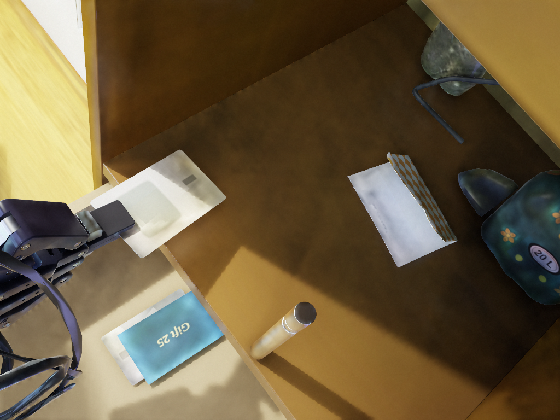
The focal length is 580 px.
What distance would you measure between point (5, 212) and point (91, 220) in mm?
73

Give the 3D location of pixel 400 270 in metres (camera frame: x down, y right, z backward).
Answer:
(0.052, 0.103, -0.494)

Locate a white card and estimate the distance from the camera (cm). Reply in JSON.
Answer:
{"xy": [178, 193], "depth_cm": 42.9}

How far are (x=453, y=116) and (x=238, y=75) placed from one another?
0.744ft

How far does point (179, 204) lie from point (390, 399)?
22.0cm

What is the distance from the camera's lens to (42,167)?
1604 millimetres

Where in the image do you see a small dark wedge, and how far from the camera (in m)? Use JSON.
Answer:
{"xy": [483, 200], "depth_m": 0.520}

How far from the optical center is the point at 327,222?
0.49 m

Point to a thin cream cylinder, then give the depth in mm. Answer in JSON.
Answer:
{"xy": [285, 330], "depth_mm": 348}

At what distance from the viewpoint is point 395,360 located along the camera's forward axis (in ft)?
1.51

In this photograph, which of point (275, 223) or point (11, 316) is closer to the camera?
point (11, 316)

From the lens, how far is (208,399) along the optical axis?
526 millimetres

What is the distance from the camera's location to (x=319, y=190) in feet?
1.66

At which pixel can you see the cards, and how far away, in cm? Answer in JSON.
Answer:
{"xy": [173, 339], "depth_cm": 53.4}

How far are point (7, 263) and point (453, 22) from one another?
0.14 meters

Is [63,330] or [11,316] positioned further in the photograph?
[63,330]

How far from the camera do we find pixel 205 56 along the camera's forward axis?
0.43 meters

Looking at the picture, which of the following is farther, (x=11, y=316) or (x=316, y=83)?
(x=316, y=83)

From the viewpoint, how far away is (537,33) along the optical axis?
10.5 cm

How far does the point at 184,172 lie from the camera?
0.44m

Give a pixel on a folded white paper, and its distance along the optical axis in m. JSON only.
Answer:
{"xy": [400, 205], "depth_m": 0.519}

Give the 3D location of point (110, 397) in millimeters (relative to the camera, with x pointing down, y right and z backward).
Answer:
(164, -149, -505)
